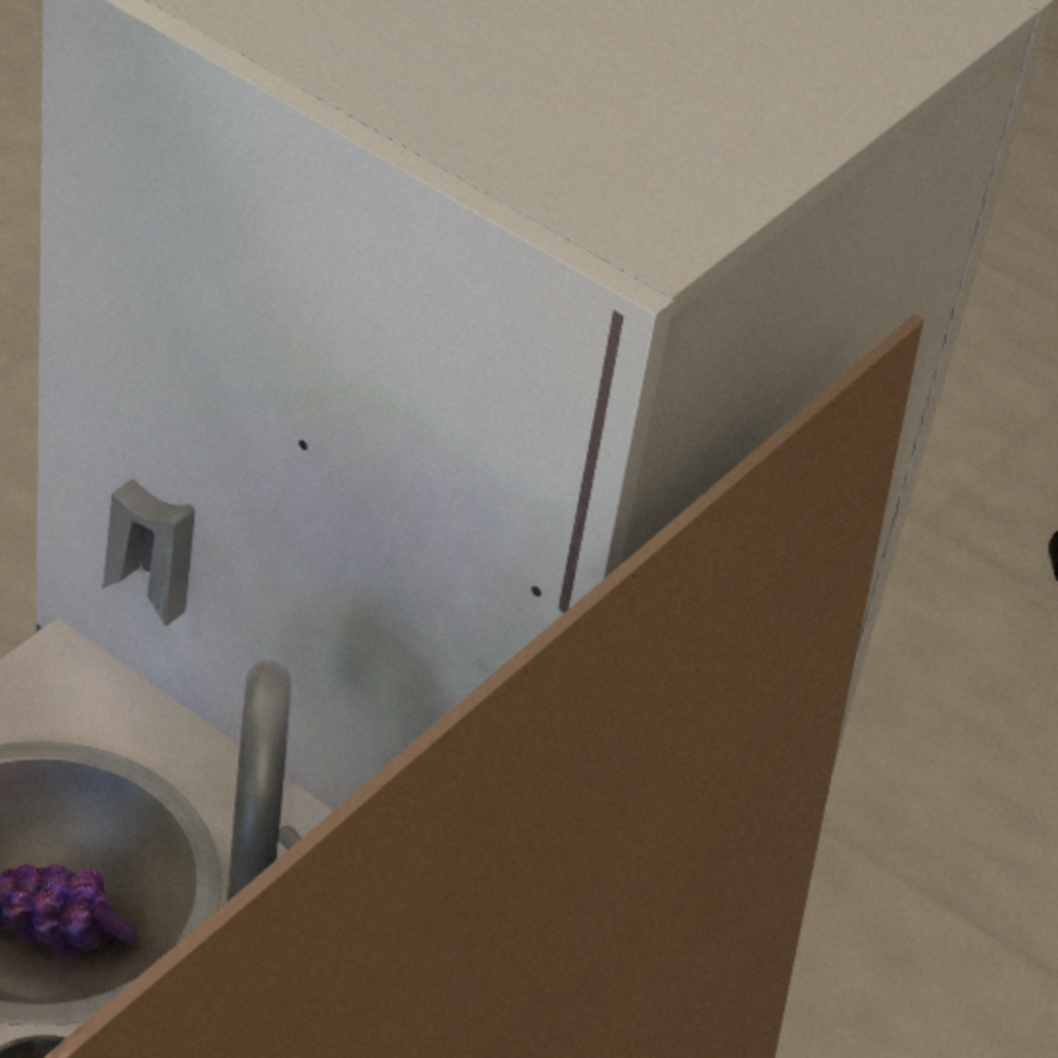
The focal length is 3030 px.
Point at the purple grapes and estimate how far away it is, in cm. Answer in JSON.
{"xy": [39, 903], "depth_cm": 138.2}
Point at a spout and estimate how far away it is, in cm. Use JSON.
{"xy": [260, 683], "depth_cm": 124.2}
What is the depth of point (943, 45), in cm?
124.2
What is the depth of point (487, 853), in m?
1.11
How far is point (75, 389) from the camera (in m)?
1.38
